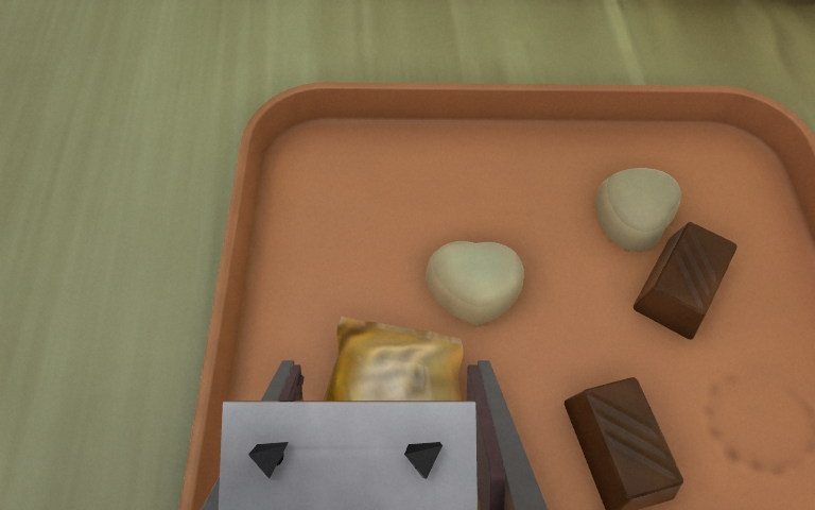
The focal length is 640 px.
From the lens, the white chocolate heart near (634, 206) is about 23.2cm away.
To bring the tool in line with the white chocolate heart near (634, 206), nudge it right.
To point straight at the white chocolate heart near (634, 206), the robot's hand shifts in its camera picture up.
